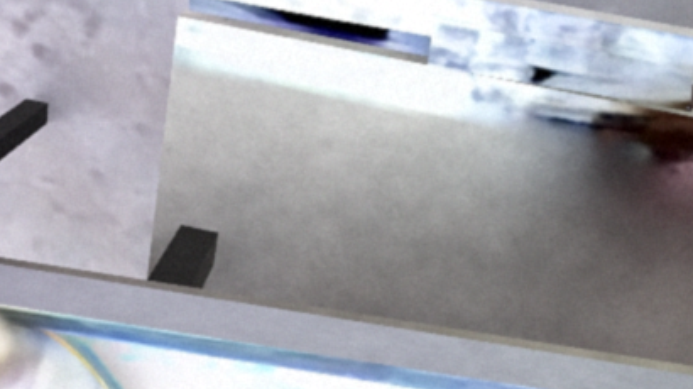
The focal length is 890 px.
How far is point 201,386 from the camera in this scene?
394 mm

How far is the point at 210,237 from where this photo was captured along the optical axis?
716mm

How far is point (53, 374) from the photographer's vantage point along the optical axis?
373mm

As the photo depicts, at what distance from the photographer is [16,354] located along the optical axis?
369mm

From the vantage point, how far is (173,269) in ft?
2.170

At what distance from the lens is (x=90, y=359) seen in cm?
39.3

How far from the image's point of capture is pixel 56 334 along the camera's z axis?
0.390 m

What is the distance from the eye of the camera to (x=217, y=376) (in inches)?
15.39

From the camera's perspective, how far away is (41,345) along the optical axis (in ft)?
1.226
